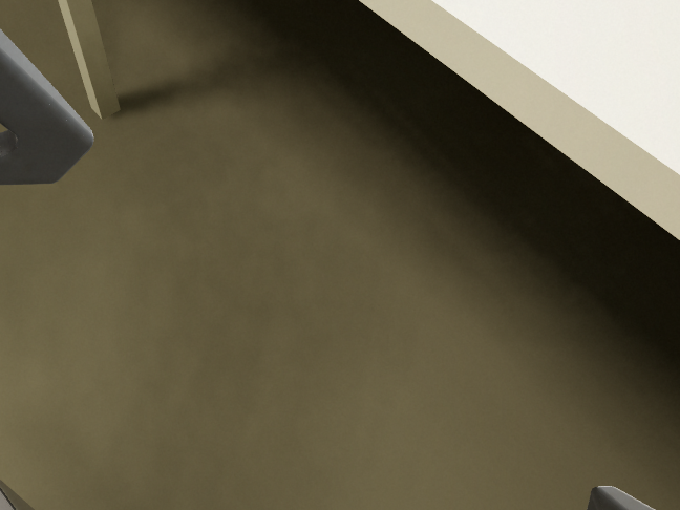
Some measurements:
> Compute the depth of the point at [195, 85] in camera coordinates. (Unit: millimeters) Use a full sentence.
Relative to the camera, the point at [195, 85] sits at a depth of 1364 millimeters.
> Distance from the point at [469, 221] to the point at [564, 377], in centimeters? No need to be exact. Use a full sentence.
Going straight from the point at [564, 377] to the point at [469, 221] covers 29 centimeters.
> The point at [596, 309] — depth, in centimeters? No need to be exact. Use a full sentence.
The point at [596, 309] lies at roughly 114 centimeters from the camera.
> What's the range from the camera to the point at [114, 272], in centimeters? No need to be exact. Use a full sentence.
The point at [114, 272] sits 112 centimeters from the camera.
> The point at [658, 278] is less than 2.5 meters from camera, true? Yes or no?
yes
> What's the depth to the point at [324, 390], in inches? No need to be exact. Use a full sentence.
From the viewpoint of this photo, the point at [324, 390] is 41 inches away.
